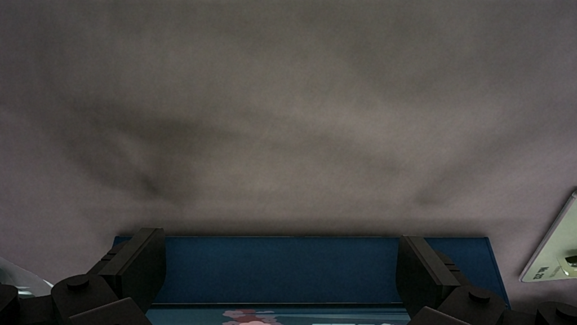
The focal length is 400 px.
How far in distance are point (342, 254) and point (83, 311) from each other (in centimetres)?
10.4

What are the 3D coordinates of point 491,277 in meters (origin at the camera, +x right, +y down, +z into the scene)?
(0.083, 0.047, 0.161)

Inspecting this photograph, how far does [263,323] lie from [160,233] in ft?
0.195

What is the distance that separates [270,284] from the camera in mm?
159

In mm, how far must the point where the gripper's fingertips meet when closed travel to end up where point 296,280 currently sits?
18

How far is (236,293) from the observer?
0.513 feet

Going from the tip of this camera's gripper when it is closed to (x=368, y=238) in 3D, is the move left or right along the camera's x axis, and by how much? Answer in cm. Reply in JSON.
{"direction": "right", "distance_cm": 3.7}

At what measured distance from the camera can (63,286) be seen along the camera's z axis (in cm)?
9.8

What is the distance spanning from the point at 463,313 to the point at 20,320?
10.4cm

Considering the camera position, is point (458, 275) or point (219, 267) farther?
point (219, 267)

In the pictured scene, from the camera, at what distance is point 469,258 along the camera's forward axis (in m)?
0.167

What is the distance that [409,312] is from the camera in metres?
0.129

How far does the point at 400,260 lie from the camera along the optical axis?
14.1 centimetres

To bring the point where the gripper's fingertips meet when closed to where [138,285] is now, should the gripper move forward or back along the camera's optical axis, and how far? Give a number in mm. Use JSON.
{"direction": "back", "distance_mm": 32}

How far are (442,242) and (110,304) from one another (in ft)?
0.448

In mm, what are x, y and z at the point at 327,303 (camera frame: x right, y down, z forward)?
(15, 54, 153)

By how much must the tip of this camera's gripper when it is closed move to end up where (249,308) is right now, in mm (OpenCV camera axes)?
(-12, 23, 0)

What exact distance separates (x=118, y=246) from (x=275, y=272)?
6.2 centimetres

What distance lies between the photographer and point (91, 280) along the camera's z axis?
4.01 inches

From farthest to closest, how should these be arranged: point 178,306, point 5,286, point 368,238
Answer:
point 368,238
point 178,306
point 5,286

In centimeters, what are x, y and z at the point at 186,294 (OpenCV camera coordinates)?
(-4.0, 5.2, 15.6)

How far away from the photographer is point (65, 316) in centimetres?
8.7

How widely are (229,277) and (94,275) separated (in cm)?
6.4

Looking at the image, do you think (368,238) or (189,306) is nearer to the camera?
(189,306)

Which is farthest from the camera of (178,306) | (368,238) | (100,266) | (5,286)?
(368,238)

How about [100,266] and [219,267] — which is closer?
[100,266]

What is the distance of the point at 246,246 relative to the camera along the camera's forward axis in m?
0.168
